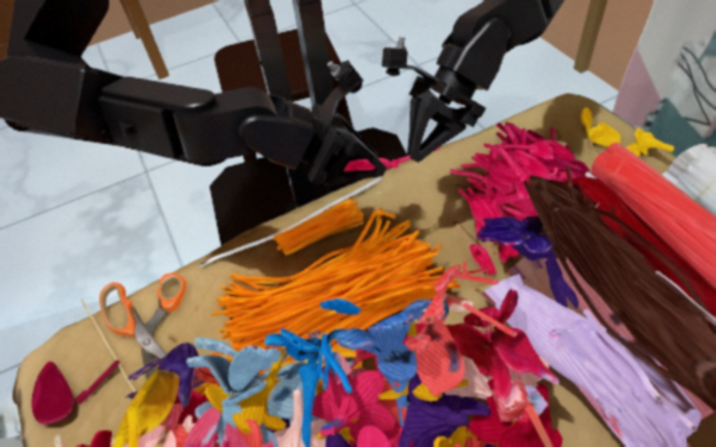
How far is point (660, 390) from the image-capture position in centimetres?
57.3

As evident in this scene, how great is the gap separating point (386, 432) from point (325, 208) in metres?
0.381

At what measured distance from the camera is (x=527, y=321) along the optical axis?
708mm

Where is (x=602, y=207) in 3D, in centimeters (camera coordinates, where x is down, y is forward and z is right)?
(-2.0, 69.2, 30.1)

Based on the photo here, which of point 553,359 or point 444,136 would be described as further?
point 444,136

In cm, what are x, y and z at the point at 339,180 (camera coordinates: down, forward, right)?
(-5.3, 69.4, -2.3)

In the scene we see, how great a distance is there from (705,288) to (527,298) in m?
0.204

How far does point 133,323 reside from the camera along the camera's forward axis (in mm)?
814

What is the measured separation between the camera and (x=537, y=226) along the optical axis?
0.725 meters

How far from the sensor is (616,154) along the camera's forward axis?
690mm

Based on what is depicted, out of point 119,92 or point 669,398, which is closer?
point 669,398

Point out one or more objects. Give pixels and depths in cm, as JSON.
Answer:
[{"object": "coral flower", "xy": [441, 359], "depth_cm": 62.2}, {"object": "orange handled scissors", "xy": [153, 351], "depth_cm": 78.7}, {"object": "purple flower", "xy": [505, 229], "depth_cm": 69.2}, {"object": "blue flower", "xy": [312, 347], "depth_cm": 60.1}]

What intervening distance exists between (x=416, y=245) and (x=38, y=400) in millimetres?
565

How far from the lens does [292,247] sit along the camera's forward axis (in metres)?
0.879

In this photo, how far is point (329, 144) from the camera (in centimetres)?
65.1

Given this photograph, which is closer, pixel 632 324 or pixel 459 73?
pixel 632 324

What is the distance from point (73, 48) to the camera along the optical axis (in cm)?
77.0

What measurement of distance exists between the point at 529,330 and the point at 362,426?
24.0 centimetres
